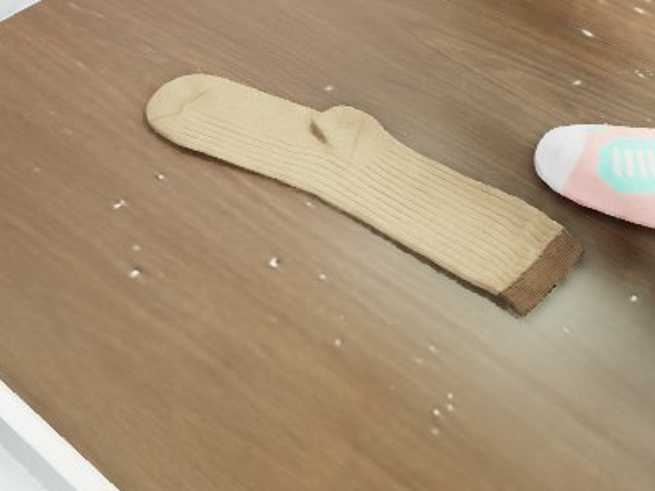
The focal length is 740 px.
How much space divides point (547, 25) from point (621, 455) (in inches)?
15.17

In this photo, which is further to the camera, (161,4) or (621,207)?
(161,4)

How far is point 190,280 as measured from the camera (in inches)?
17.75

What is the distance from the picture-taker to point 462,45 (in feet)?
2.013

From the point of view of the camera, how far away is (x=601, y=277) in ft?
1.546

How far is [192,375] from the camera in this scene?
0.410 m

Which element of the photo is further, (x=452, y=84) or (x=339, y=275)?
(x=452, y=84)

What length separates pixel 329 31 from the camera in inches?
24.19

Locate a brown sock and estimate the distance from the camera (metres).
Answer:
(413, 195), 0.501 metres

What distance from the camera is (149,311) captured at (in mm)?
435

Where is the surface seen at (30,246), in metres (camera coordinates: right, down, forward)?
(-0.187, 0.001, 0.460)

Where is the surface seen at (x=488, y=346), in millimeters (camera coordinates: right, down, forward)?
(95, 59, 434)

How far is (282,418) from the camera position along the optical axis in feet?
1.305

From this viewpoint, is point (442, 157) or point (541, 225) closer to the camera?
point (541, 225)

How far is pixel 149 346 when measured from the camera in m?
0.421

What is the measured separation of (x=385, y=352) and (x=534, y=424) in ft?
0.297

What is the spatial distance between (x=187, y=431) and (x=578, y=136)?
347mm

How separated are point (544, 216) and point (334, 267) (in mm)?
146
